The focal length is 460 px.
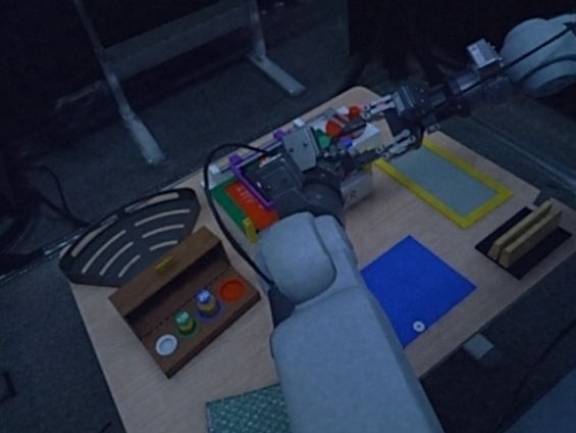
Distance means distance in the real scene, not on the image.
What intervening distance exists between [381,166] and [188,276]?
445 mm

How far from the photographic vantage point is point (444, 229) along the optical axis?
84.2 cm

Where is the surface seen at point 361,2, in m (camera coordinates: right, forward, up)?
(0.316, 1.976, 0.924)

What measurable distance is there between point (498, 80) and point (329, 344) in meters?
0.47

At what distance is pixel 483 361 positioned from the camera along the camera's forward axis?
1.24 meters

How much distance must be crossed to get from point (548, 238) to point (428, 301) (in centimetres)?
23.3

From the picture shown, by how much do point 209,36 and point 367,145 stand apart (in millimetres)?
1446

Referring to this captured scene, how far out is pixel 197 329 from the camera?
29.11 inches

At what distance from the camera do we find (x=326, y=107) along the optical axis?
1.11m

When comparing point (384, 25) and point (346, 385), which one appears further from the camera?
point (384, 25)

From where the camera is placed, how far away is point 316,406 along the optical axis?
0.34 m

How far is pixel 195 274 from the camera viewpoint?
80.8 centimetres

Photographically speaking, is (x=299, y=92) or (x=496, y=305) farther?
(x=299, y=92)

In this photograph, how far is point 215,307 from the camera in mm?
747

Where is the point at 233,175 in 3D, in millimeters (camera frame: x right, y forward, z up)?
(-110, 925, 84)

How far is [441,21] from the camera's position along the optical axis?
1983 millimetres

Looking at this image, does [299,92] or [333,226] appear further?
[299,92]
